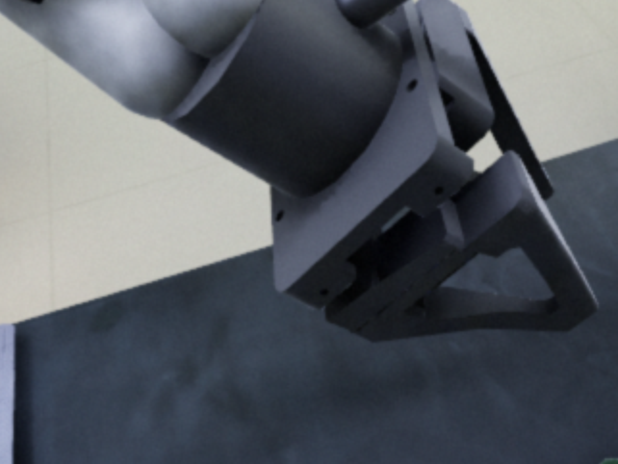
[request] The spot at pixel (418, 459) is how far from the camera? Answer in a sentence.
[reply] Judging by eye, the spot at pixel (418, 459) is 14.2 in from the camera.
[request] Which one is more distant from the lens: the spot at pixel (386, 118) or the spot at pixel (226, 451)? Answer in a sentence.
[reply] Of the spot at pixel (386, 118) and the spot at pixel (226, 451), the more remote from the camera is the spot at pixel (226, 451).
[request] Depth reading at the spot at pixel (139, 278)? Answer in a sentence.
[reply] In this image, the depth of the spot at pixel (139, 278) is roughly 65.6 in.
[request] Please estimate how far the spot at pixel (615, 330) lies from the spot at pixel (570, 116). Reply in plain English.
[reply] Straight-line distance, the spot at pixel (615, 330) to the spot at pixel (570, 116): 56.9 in.
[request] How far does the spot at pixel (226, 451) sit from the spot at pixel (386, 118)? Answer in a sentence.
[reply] The distance separating the spot at pixel (386, 118) and the spot at pixel (226, 451) is roughly 7.1 in.
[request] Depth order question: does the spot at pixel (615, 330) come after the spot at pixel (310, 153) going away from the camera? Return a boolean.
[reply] true
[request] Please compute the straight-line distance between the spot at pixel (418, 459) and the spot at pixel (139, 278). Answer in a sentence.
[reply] A straight line from the spot at pixel (418, 459) to the spot at pixel (139, 278) would be 53.1 in long.
